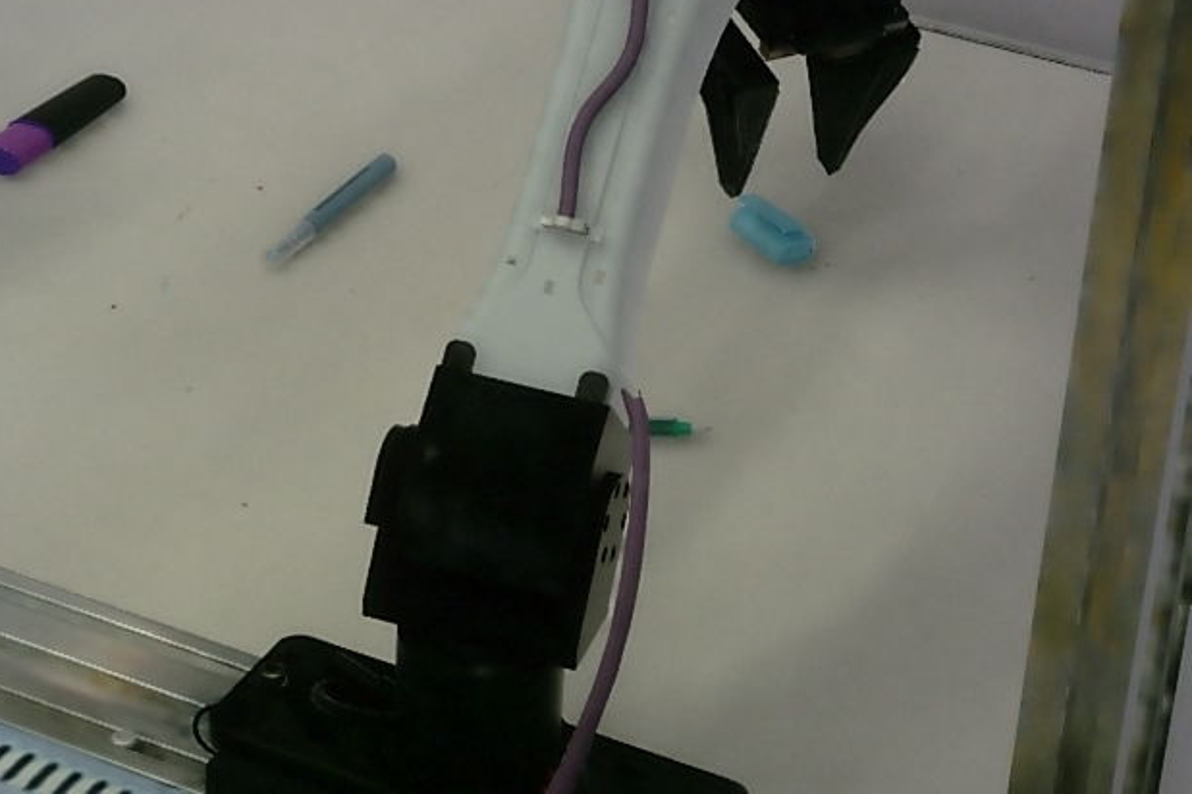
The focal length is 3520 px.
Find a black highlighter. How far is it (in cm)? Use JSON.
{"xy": [95, 93], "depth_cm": 180.8}
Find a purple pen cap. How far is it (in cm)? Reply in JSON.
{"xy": [29, 139], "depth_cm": 175.8}
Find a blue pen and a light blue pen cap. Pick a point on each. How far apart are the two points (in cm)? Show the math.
Blue pen: pixel (338, 199), depth ≈ 172.6 cm
Light blue pen cap: pixel (785, 230), depth ≈ 170.1 cm
Gap in the image plane ≈ 21.8 cm
Depth gap = 172.6 − 170.1 = 2.5 cm
Distance = √(gap in the image plane² + depth gap²) = √(21.8² + 2.5²) = 21.9 cm
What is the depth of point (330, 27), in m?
1.92
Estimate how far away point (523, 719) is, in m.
1.27
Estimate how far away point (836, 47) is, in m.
1.63
